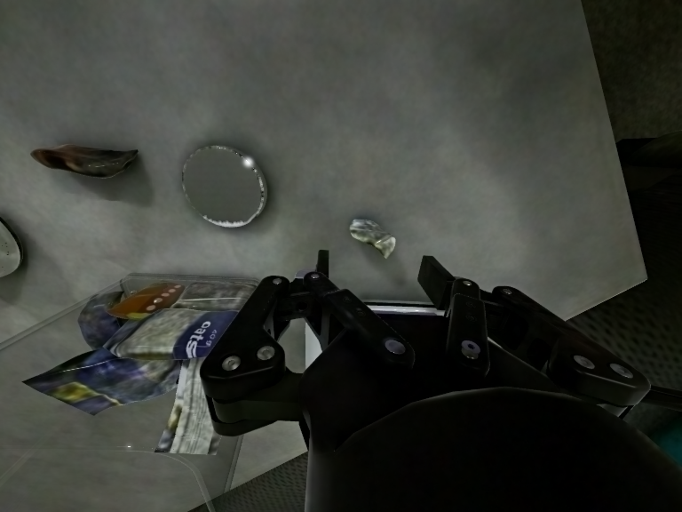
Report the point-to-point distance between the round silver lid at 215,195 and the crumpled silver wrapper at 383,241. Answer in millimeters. 140 millimeters
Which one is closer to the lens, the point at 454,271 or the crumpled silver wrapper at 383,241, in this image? The crumpled silver wrapper at 383,241
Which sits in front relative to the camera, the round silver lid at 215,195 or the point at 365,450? The point at 365,450
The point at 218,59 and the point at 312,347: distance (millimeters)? 249 millimeters
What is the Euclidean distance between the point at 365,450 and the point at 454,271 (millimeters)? 229 millimeters
